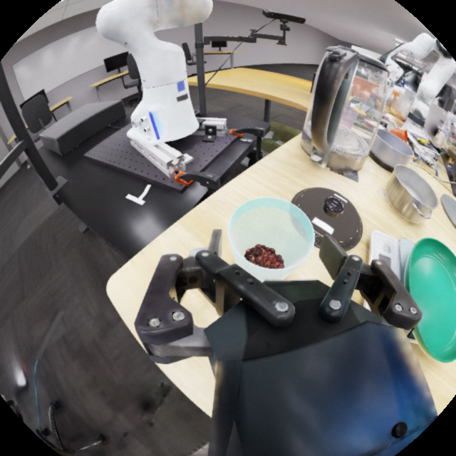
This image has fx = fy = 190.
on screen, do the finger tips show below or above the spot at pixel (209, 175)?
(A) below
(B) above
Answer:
(A) below
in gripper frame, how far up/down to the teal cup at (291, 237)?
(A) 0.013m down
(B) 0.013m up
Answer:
(A) 0.013m down
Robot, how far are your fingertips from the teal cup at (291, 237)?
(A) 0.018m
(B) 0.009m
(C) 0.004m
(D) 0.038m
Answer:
(D) 0.038m
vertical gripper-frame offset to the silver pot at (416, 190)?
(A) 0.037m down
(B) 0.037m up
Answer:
(B) 0.037m up
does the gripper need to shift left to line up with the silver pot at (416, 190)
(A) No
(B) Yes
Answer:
(A) No
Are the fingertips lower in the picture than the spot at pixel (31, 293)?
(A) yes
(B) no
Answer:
(B) no
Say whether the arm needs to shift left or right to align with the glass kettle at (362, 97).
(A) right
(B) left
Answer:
(A) right
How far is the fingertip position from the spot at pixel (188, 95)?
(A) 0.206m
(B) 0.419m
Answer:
(B) 0.419m
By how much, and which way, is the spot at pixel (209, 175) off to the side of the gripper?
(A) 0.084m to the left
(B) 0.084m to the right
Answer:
(A) 0.084m to the left
